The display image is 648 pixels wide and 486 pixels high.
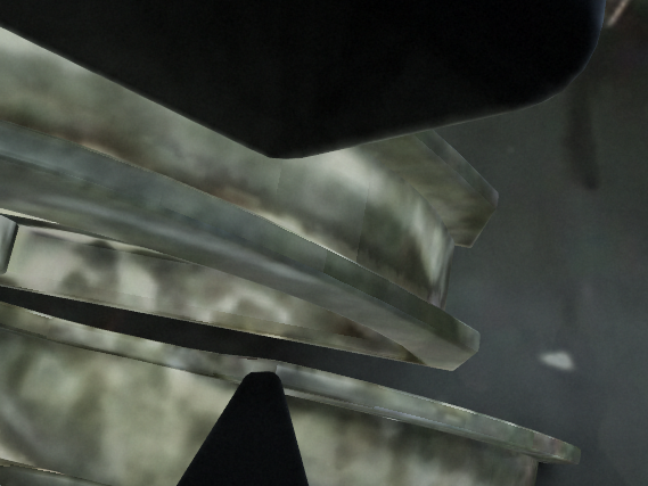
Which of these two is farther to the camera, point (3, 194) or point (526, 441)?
point (526, 441)

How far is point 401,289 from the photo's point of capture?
117 millimetres

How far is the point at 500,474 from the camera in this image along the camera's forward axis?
0.586ft

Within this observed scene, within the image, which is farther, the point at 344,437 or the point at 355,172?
the point at 344,437

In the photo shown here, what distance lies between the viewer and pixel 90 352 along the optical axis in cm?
14.8

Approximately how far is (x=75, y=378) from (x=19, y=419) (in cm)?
1.2

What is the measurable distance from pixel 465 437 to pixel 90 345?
0.255 ft

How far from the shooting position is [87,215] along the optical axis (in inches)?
3.73

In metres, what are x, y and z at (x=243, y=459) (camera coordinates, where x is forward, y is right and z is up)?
(0.094, -0.009, -0.025)

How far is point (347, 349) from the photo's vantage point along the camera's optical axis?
16.1 centimetres

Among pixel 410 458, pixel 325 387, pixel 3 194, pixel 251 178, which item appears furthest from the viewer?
pixel 410 458

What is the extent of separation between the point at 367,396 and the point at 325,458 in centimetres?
2.2

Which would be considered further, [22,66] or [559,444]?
[559,444]

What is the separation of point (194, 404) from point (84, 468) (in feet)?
0.071

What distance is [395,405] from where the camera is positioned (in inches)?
5.44

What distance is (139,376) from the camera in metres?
0.147

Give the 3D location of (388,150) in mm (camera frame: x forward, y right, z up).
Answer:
(127, 10, 14)

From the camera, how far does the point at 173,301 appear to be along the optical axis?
163 millimetres

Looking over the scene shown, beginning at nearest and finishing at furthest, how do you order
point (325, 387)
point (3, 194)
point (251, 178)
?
point (3, 194)
point (251, 178)
point (325, 387)

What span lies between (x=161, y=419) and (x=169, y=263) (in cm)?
3.4

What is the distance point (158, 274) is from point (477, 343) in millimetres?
66

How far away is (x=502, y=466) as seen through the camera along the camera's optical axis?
0.179 metres

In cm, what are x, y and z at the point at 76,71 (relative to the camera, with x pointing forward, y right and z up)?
(10.3, -3.1, 2.2)
